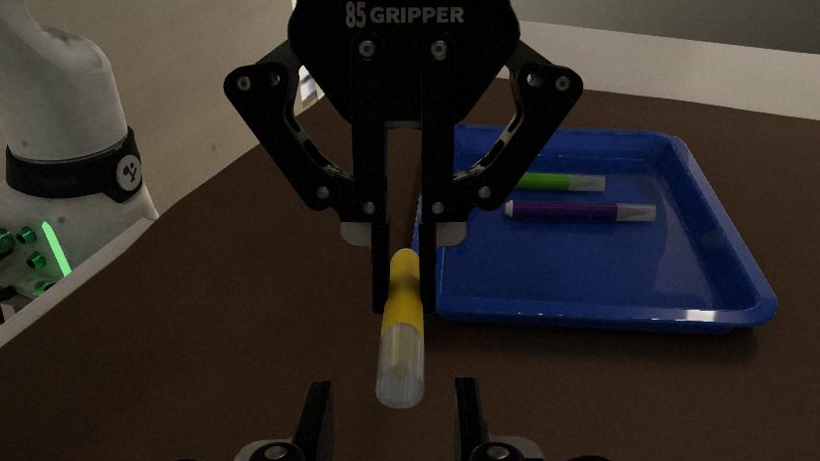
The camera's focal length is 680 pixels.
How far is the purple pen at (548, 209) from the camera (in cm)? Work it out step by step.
Physical size ≈ 10.1 cm
Endpoints: (504, 208), (617, 211)
Size in pixels = √((617 - 504)² + (211 - 208)²) = 113 px
Depth = focal length · physical size / size in pixels = 680 · 10.1 / 113 = 60.8 cm
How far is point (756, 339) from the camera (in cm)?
49.6
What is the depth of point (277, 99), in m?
0.25
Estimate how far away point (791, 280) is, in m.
0.56
